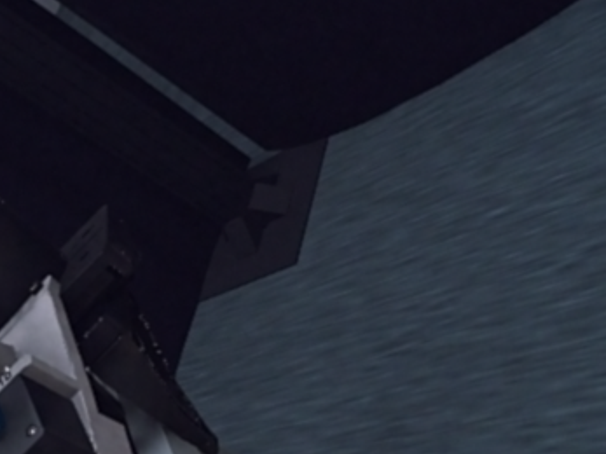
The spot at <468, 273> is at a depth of 1.56 meters.
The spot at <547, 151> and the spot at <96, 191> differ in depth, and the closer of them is the spot at <547, 151>.
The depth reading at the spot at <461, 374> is 1.46 meters.
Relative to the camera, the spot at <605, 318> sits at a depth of 1.32 meters.
